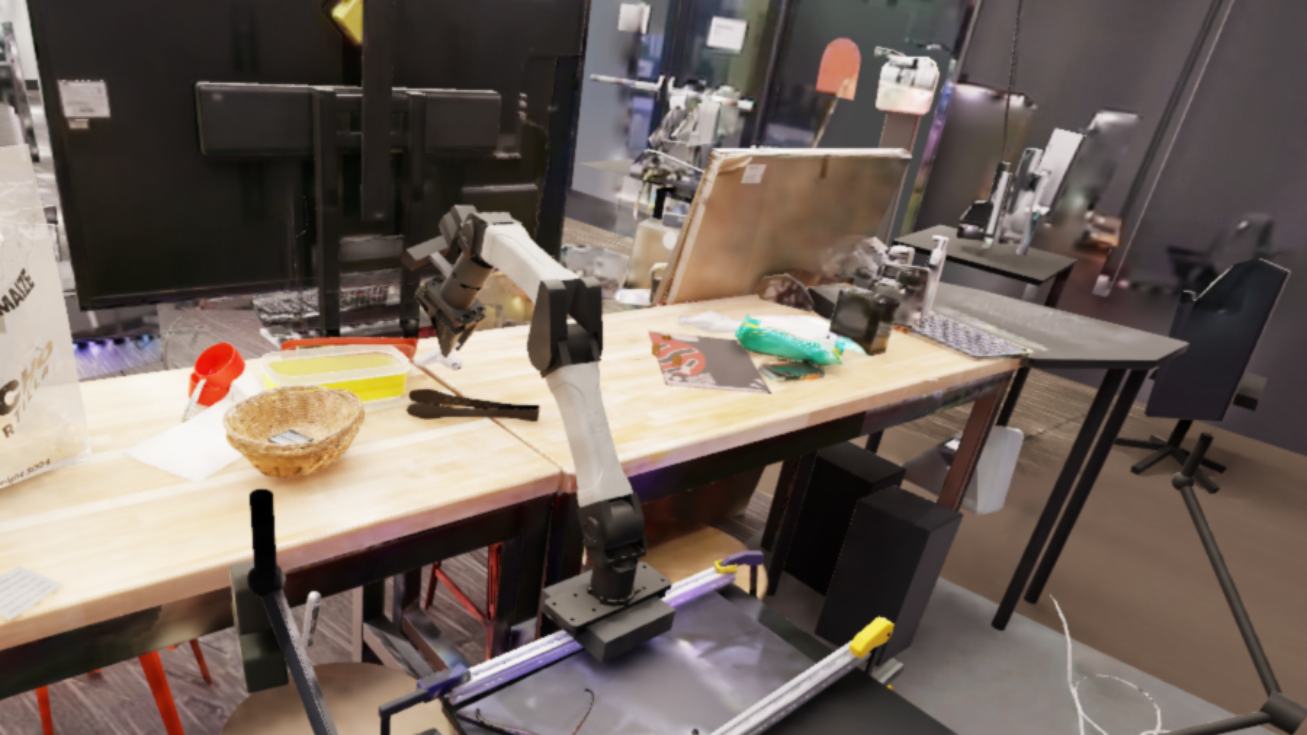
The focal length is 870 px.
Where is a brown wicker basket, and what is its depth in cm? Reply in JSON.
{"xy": [328, 426], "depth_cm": 133.9}
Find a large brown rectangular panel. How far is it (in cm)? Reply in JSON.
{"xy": [850, 199], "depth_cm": 237.5}
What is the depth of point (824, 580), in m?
2.825
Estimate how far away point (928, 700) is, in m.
2.460
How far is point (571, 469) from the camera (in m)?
1.376
